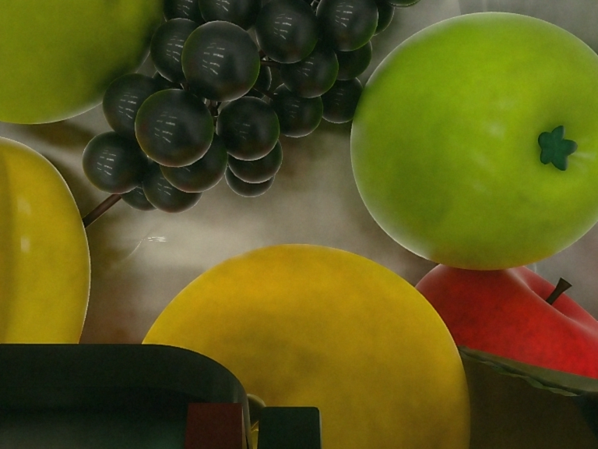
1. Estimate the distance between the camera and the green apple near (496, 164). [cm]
About 13.6cm
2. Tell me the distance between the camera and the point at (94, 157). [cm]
About 13.9cm
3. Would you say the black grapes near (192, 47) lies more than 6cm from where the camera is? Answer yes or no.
Yes
